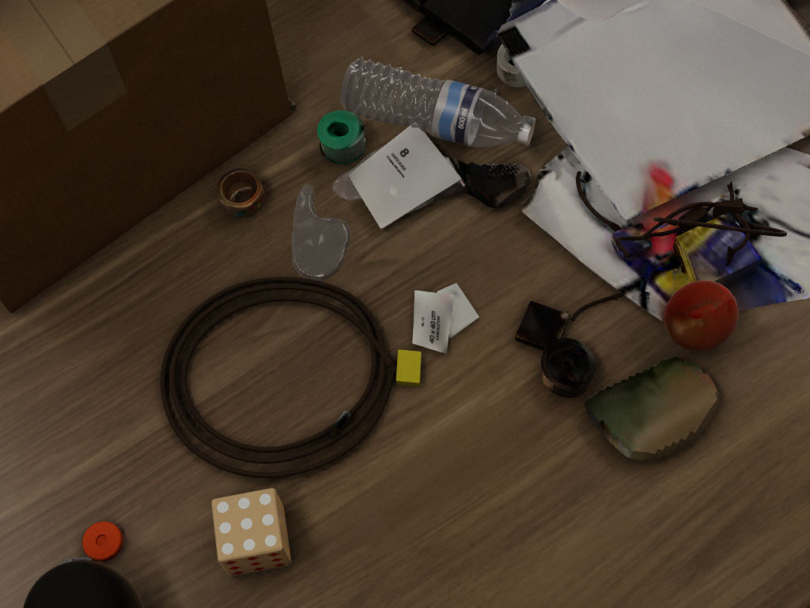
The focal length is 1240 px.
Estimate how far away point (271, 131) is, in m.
1.32
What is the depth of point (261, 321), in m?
1.23
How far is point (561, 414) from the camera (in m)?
1.17
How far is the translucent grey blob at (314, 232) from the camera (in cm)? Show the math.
Physical span: about 5.9 cm
Endpoints: (293, 231), (351, 235)
Apparent span = sqrt((351 - 293)^2 + (235 - 231)^2) = 58 px
Distance from the camera = focal length * physical span / apparent span = 1240 * 5.9 / 58 = 126.1 cm
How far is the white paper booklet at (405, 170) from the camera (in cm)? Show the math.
Physical span: about 9.4 cm
Endpoints: (361, 198), (438, 150)
Apparent span = sqrt((438 - 361)^2 + (198 - 150)^2) = 91 px
Distance from the camera = focal length * physical span / apparent span = 1240 * 9.4 / 91 = 128.1 cm
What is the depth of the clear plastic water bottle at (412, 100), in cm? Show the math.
Physical span: about 18.7 cm
Endpoints: (342, 82), (518, 128)
Apparent span = sqrt((518 - 342)^2 + (128 - 82)^2) = 182 px
Distance from the camera = focal length * physical span / apparent span = 1240 * 18.7 / 182 = 127.4 cm
